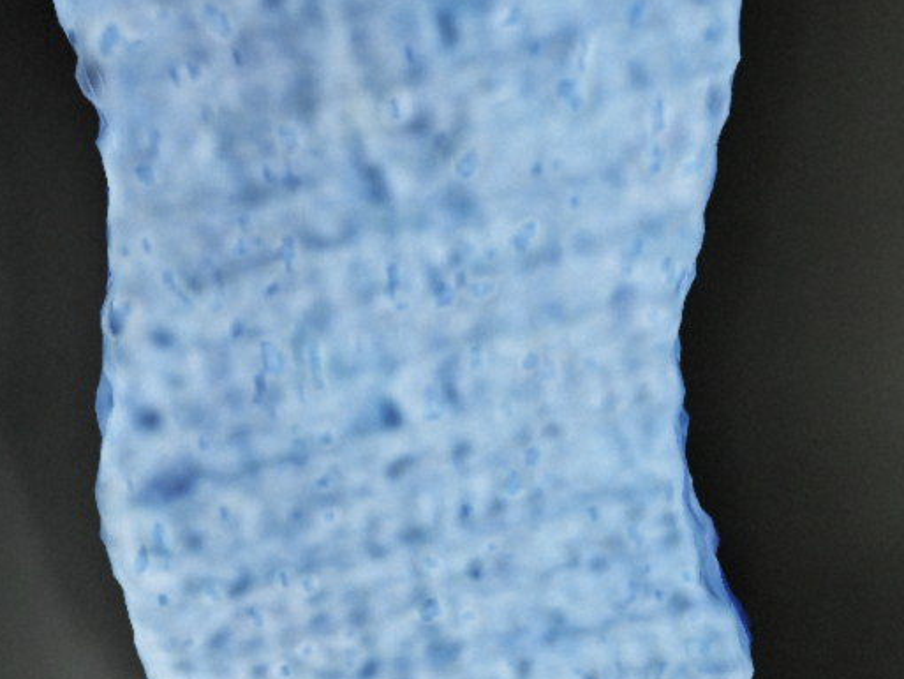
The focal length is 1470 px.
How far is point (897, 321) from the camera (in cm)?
15.7
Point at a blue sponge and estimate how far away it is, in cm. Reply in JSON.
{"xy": [392, 253], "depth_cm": 13.6}
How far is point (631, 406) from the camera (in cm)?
14.3
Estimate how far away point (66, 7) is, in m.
0.13
